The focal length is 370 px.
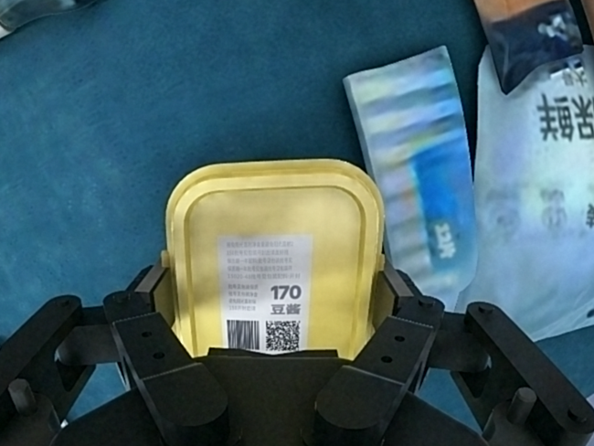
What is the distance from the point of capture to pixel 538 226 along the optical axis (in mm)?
172

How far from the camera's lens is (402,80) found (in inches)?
5.98

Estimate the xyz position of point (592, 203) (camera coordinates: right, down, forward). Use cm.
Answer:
(17.2, -1.1, 16.9)

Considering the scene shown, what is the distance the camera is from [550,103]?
15.8 centimetres

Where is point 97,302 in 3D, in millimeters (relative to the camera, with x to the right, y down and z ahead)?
(-115, 47, 190)

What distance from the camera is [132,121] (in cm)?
16.4

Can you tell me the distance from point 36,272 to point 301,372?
19.0 centimetres

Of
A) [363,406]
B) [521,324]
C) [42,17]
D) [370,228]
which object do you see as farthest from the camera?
[521,324]

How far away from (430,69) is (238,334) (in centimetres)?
13.9

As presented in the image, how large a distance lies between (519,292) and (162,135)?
205 millimetres

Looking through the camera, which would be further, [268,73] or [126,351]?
[268,73]

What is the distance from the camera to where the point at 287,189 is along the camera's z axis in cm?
12.0

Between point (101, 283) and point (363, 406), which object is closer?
point (363, 406)

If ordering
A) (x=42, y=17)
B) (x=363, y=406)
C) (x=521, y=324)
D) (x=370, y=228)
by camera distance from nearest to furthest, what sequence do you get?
1. (x=363, y=406)
2. (x=370, y=228)
3. (x=42, y=17)
4. (x=521, y=324)

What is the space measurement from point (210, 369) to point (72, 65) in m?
0.167

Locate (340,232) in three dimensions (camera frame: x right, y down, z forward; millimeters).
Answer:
(15, 3, 125)

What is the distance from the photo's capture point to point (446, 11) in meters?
0.156

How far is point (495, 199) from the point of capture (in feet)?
0.562

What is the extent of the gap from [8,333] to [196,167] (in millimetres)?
183

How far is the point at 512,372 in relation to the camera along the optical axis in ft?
0.243

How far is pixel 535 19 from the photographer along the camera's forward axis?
14.1 cm

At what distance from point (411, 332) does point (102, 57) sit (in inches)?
7.01

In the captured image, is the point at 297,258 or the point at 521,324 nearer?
the point at 297,258
